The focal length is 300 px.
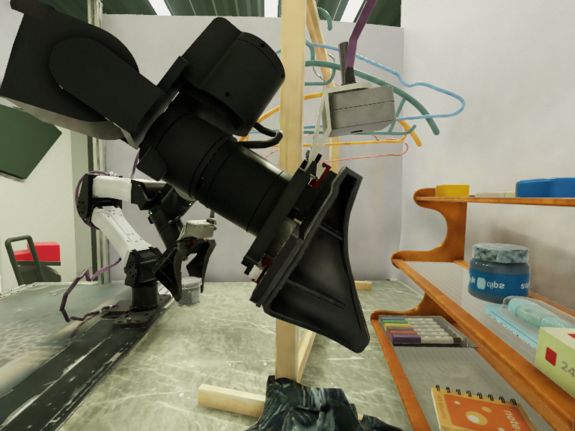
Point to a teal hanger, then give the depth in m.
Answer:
(405, 96), 0.483 m

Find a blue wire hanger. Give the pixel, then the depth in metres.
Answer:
[462, 107], 0.332 metres

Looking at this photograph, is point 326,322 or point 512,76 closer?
point 326,322

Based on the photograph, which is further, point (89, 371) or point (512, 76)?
point (512, 76)

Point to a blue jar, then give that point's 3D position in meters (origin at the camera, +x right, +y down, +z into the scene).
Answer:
[493,284], at (0.263, 0.089, 0.383)

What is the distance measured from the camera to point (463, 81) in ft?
2.346

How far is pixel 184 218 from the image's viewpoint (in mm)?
1031

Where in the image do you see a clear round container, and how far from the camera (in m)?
(194, 300), 0.639 m

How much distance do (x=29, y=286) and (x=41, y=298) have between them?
20.7cm

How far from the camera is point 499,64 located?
1.939ft

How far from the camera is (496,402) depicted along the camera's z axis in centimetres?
38.6

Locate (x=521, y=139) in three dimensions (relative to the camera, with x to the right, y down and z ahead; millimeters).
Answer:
(419, -136, 536)

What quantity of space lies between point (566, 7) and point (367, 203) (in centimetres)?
68.0

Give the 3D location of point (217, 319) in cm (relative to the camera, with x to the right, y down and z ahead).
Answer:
(-16.5, 24.7, 70.7)

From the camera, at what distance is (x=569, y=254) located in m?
0.448

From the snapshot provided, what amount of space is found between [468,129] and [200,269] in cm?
69.5

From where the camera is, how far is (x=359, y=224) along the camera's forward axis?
106.2 cm

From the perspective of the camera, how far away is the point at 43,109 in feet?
0.571

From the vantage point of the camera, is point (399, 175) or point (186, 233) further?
point (399, 175)

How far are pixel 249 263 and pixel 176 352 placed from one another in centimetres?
46.3

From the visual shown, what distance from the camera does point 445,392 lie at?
15.92 inches
